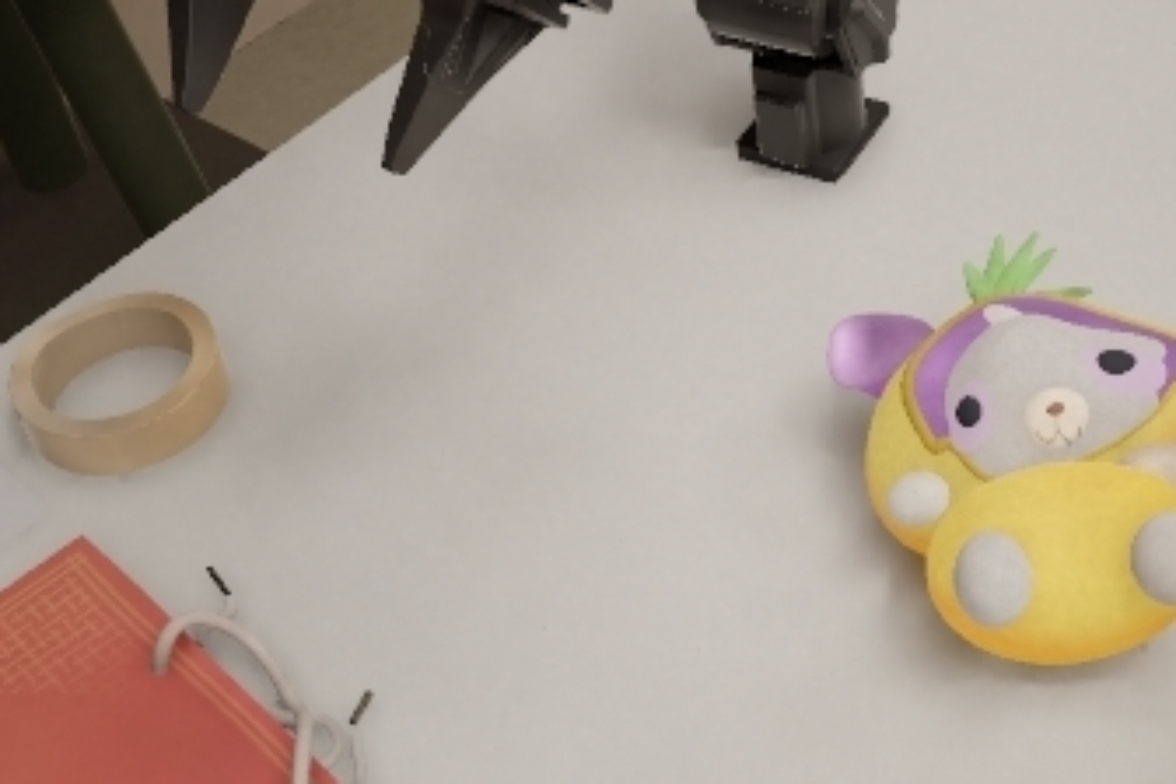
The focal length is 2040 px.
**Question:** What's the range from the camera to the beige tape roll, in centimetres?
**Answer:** 97.0

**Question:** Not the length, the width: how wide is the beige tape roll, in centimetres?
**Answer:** 9.6

